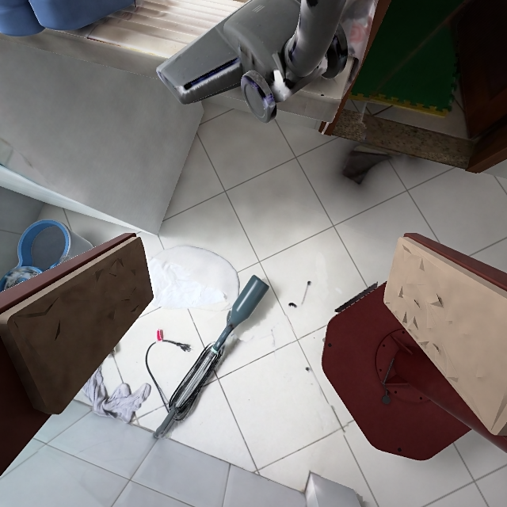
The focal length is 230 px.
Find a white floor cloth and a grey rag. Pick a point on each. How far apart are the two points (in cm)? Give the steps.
White floor cloth: at (214, 285), depth ≈ 109.4 cm
Grey rag: at (116, 403), depth ≈ 105.6 cm
Gap across the image ≈ 71.0 cm
Depth gap = 109.4 - 105.6 = 3.8 cm
Straight-line distance = √(gap across the image² + depth gap²) = √(71.0² + 3.8²) = 71.1 cm
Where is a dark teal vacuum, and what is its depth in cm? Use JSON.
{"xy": [256, 295], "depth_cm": 99.3}
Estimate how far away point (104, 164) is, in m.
0.713
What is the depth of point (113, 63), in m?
0.361
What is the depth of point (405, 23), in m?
1.253
